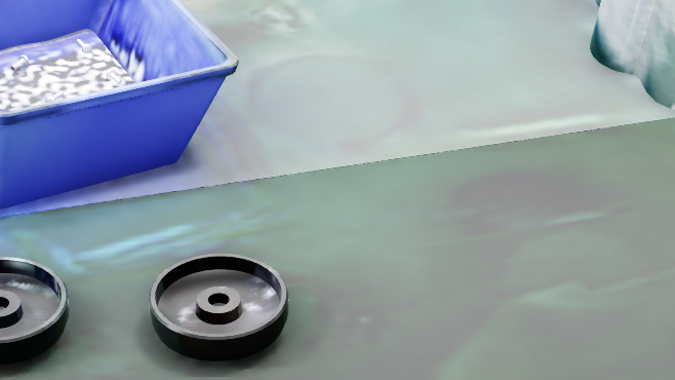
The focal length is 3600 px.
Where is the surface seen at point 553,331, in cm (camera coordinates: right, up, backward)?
(9.9, -6.5, -165.2)

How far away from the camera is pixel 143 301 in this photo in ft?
5.485

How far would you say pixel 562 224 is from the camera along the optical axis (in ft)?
5.636

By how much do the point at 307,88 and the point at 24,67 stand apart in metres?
0.142

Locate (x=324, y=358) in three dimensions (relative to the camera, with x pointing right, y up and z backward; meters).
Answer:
(-0.006, -0.077, -1.636)

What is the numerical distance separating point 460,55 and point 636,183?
13.8 centimetres

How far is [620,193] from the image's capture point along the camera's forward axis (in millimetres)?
1738

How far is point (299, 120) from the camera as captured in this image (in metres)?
1.789

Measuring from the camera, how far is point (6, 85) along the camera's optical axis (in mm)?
1794

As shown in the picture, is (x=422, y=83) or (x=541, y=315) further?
(x=422, y=83)

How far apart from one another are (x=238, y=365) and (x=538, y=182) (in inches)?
7.85

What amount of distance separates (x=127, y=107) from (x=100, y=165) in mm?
38

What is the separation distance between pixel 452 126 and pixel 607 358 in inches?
7.69

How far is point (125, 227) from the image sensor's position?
1.718 m

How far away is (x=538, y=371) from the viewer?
5.341ft

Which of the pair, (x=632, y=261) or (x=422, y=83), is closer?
(x=632, y=261)

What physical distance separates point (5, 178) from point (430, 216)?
0.667 feet

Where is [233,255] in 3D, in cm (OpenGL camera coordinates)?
(-4.8, -3.0, -166.7)

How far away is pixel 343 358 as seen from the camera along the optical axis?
5.368 ft

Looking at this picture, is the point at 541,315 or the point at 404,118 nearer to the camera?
the point at 541,315

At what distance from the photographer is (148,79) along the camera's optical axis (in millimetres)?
1789
